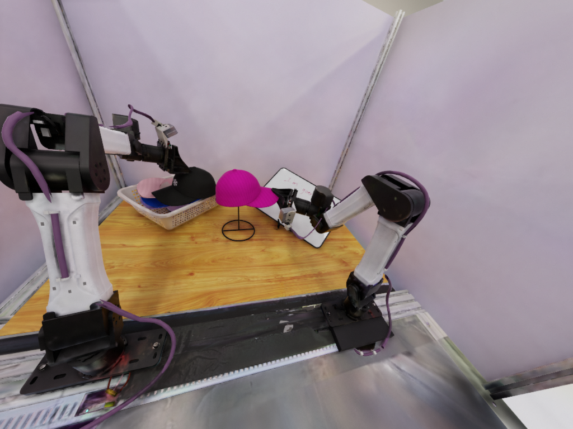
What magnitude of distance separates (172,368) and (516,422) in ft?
2.71

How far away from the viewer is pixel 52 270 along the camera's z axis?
0.26 m

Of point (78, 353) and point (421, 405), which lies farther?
point (421, 405)

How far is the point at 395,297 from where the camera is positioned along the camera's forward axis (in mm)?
640

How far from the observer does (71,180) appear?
0.25 meters

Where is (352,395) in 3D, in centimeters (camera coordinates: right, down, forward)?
(15.2, 41.8, 38.7)

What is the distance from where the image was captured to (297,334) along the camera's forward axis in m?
0.47

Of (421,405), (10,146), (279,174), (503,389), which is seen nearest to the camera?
(10,146)

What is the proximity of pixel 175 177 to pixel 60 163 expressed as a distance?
444mm

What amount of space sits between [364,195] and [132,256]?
742 mm

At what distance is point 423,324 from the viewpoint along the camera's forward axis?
56.8 cm

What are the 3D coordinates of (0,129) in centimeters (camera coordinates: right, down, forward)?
(-39.0, -11.7, 22.9)

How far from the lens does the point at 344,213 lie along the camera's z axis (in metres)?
0.48

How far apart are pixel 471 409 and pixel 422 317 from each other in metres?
0.22

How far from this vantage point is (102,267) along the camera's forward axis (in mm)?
311

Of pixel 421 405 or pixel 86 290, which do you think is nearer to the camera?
pixel 86 290

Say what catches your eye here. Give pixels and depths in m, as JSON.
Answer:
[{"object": "white plastic basket", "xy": [160, 219], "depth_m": 0.621}, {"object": "pink hat", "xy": [249, 189], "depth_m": 0.590}, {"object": "black hat", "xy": [186, 194], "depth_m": 0.672}]

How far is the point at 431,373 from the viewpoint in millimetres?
455
